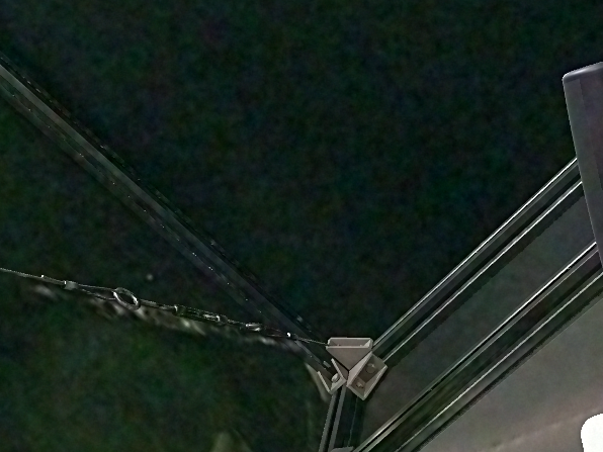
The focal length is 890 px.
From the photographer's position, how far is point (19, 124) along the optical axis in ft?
2.308

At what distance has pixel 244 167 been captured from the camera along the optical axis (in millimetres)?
724

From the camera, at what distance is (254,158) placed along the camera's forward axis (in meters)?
0.720

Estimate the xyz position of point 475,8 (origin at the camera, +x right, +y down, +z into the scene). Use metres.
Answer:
(0.134, -0.166, 0.685)

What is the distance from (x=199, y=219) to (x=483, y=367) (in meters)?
0.297

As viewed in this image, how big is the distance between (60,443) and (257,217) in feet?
0.985

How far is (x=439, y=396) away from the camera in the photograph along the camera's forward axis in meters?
0.547

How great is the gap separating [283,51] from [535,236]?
9.46 inches

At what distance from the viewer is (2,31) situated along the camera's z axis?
72.3cm

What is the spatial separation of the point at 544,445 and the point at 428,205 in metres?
0.335

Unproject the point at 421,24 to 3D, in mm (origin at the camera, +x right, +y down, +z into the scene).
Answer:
(92, -153, 684)

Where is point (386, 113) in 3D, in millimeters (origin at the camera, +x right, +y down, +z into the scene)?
(68, -88, 704)

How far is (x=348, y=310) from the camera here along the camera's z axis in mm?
752

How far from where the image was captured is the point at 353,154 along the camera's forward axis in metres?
0.714

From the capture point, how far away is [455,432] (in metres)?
0.525

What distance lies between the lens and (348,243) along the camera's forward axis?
73.6cm
